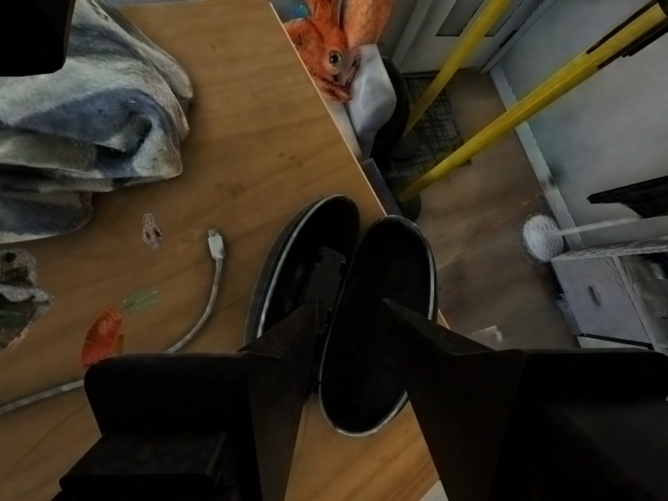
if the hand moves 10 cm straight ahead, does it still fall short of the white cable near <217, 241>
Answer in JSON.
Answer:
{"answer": false}
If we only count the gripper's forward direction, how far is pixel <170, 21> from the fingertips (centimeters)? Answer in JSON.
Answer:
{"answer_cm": 13.7}
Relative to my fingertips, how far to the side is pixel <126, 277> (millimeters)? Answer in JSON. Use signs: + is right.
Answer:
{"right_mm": -159}
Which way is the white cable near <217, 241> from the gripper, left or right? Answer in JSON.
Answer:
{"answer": "left"}
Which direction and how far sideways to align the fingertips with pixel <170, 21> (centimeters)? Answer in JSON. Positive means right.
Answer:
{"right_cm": -16.0}
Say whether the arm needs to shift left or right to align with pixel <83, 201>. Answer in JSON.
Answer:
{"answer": "left"}
